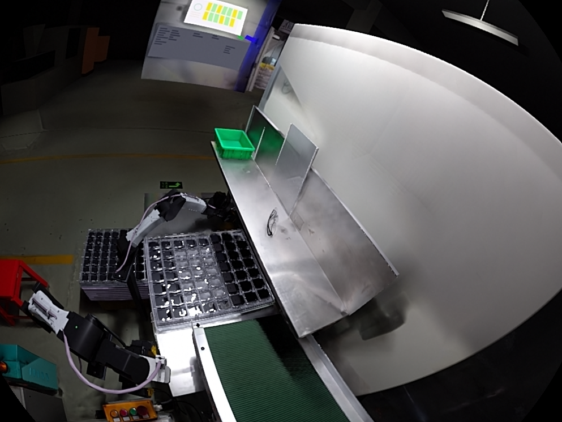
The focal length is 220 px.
**Check which of point (184, 377) and the red stool seen at (45, 284) is farther from the camera. Format: JSON**
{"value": "red stool seen at (45, 284)"}

**Which is closer to where the photo was taken from, the green plastic bin seen at (230, 144) or the green conveyor belt seen at (297, 397)? Format: JSON**
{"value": "green conveyor belt"}

**Need to know how much deeper point (326, 43) is than point (160, 369). (in mm) Format: JSON**
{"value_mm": 377}

**Hey, which is nearer the camera, point (191, 379) or point (137, 195)? Format: JSON**
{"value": "point (191, 379)"}

**What's the depth to point (177, 393)? (in mm) Format: JSON**
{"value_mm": 556}

**Find the depth of point (354, 317). (in mm) Format: JSON**
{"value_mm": 654}

